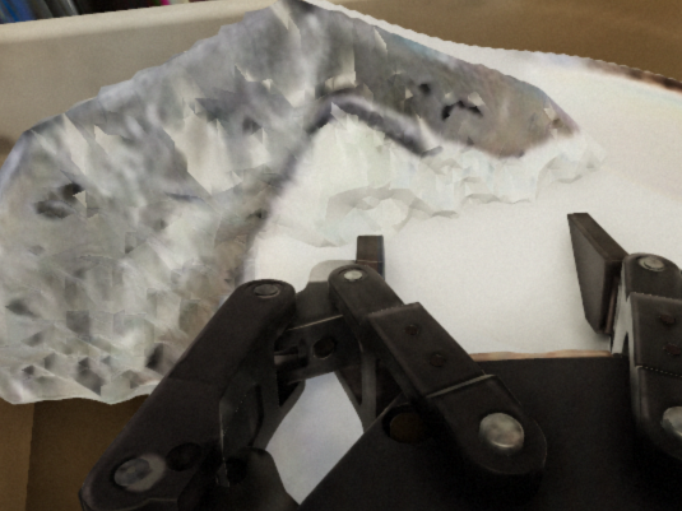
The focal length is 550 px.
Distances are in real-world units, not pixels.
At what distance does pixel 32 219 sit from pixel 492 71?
0.120 m

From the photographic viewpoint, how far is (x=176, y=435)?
3.35 inches

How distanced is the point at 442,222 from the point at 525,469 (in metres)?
0.089

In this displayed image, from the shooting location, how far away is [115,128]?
130mm

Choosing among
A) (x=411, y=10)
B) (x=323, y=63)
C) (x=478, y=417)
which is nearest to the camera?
(x=478, y=417)

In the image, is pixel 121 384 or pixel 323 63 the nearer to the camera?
pixel 323 63

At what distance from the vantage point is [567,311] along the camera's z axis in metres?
0.144

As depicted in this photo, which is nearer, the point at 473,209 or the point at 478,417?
the point at 478,417

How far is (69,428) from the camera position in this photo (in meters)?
0.313

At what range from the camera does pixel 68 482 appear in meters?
0.302

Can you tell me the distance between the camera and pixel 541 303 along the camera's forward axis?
14.5 cm

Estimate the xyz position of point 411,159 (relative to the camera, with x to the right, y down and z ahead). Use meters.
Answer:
(0.018, -0.025, 0.139)

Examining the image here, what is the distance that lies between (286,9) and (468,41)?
5.06 inches

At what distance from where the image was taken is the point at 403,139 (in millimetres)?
137

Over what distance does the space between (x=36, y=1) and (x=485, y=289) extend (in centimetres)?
117.2

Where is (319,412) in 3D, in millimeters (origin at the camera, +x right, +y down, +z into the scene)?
(-5, 37, 134)

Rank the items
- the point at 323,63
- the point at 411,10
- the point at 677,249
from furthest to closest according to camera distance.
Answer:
1. the point at 411,10
2. the point at 677,249
3. the point at 323,63

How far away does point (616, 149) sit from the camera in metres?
0.168

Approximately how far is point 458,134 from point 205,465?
100mm

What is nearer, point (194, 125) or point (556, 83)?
point (194, 125)

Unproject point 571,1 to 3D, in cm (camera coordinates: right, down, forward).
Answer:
(9.8, -10.7, 21.6)

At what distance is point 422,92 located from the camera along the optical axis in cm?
13.5

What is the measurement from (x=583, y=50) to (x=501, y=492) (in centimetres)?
22.9
